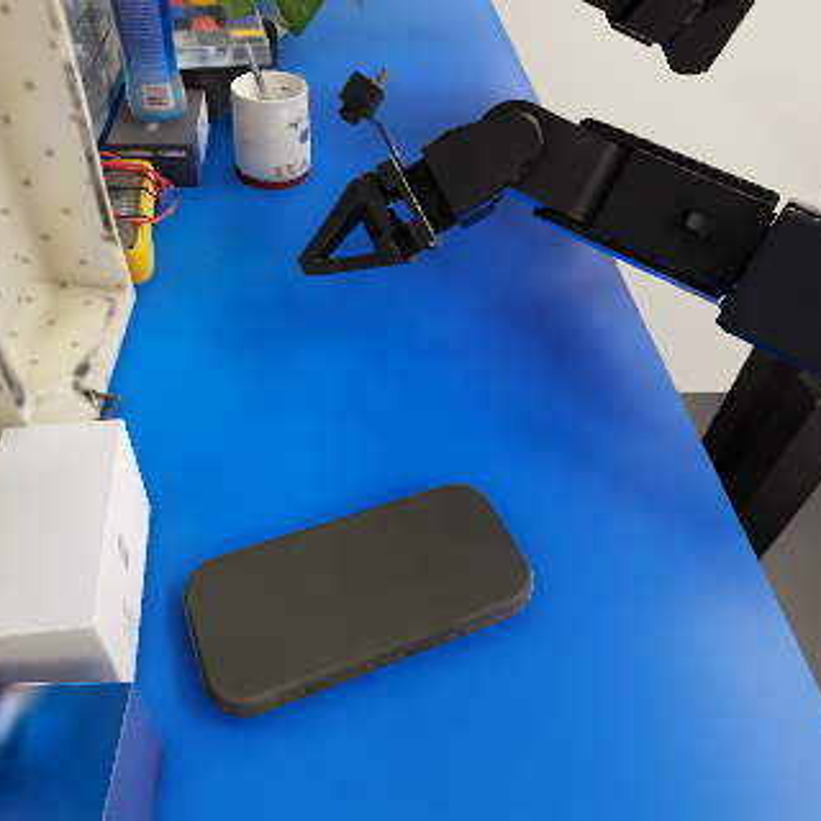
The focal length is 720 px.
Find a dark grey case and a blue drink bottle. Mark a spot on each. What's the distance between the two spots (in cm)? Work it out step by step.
Dark grey case: pixel (388, 609), depth ≈ 43.4 cm
Blue drink bottle: pixel (152, 85), depth ≈ 76.1 cm
Offset in the image plane ≈ 52.4 cm
Depth offset = 76.1 - 43.4 = 32.7 cm
Total distance = √(offset in the image plane² + depth offset²) = √(52.4² + 32.7²) = 61.8 cm
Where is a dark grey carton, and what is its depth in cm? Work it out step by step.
Location: (147, 142)
Edge pixels: (108, 138), (207, 138)
Apparent size = 207 - 108 = 99 px
True size ≈ 11.0 cm
Distance from the camera = focal length × true size / apparent size = 720 × 11.0 / 99 = 80.0 cm
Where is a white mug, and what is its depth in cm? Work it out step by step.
Location: (270, 132)
Edge pixels: (270, 71), (270, 182)
Apparent size = 182 - 71 = 111 px
True size ≈ 12.2 cm
Distance from the camera = focal length × true size / apparent size = 720 × 12.2 / 111 = 79.1 cm
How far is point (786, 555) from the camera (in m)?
1.111
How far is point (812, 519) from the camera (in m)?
1.162
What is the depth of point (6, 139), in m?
0.538
